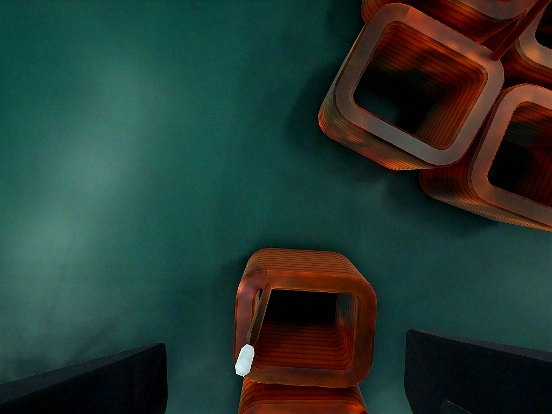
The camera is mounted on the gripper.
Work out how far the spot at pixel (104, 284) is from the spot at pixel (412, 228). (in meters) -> I'd say 0.088 m.
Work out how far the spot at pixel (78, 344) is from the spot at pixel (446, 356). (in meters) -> I'd say 0.095 m.
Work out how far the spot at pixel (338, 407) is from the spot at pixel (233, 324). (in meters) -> I'd say 0.035 m.
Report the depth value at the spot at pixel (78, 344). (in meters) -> That's 0.091 m.
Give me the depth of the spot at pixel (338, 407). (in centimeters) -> Estimated at 6.7 cm.
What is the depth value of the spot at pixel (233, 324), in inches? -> Maybe 3.5 in.
